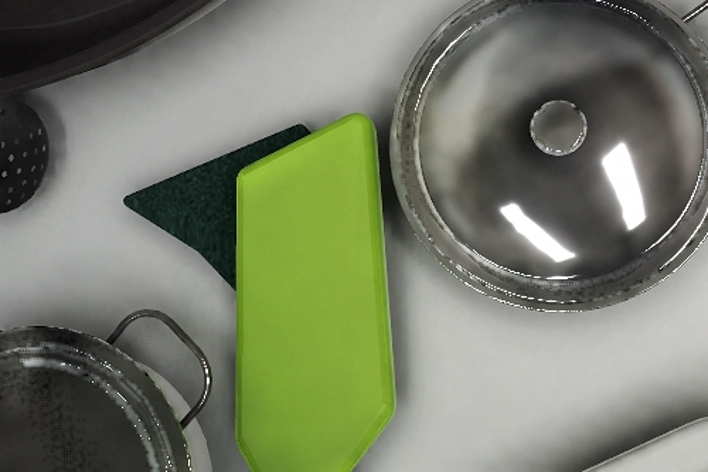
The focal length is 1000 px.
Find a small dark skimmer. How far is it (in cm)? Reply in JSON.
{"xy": [33, 143], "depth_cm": 33.6}
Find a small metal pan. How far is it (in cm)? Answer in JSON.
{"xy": [415, 226], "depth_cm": 29.2}
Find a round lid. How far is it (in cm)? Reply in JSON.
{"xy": [506, 155], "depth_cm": 28.6}
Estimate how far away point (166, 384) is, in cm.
31.1
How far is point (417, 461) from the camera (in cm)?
30.8
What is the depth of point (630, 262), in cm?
28.3
